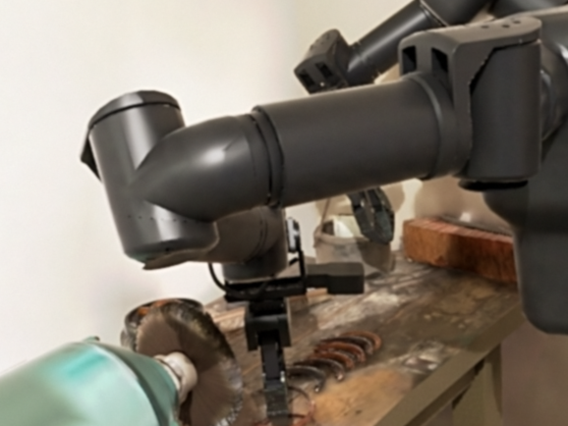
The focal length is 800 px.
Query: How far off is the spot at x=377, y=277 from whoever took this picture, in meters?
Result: 1.54 m.
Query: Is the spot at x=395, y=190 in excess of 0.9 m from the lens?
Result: Yes.
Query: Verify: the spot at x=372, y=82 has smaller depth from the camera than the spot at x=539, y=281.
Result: No.
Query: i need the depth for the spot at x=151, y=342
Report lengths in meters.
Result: 0.96 m.
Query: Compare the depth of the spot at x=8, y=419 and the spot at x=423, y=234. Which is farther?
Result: The spot at x=423, y=234.
